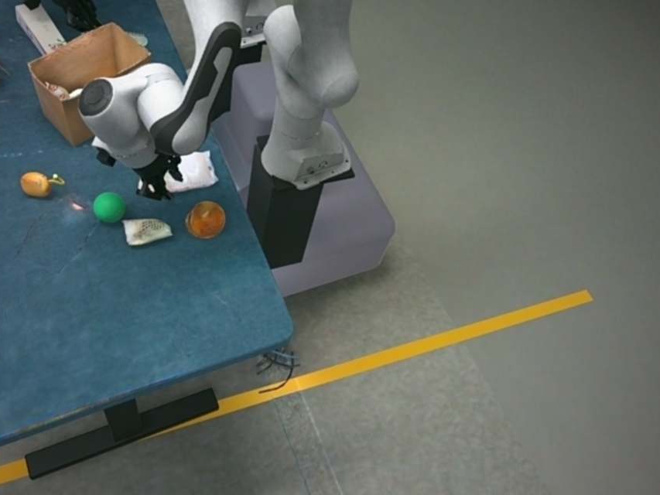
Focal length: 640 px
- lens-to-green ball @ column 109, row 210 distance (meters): 1.37
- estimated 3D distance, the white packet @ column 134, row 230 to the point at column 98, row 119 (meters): 0.37
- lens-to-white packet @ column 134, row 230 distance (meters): 1.41
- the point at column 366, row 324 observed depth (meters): 2.25
